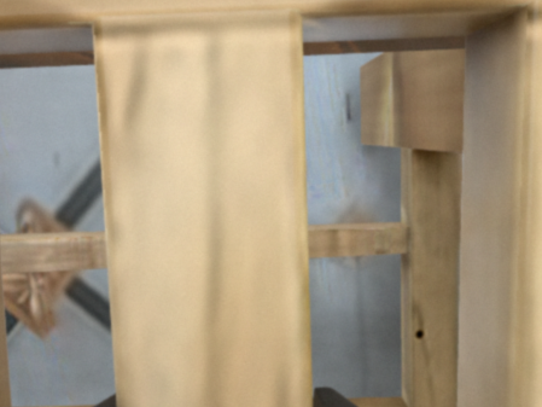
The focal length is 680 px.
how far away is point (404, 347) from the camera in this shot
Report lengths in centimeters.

It's roughly 39.6 cm from the lens.

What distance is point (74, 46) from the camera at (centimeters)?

Depth: 9.6 cm.

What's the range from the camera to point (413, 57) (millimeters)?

It's about 343 mm away.

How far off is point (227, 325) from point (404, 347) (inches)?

Roughly 13.0 in in a straight line.

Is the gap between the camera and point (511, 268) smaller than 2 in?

no

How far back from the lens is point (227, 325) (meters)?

That's 0.083 m.

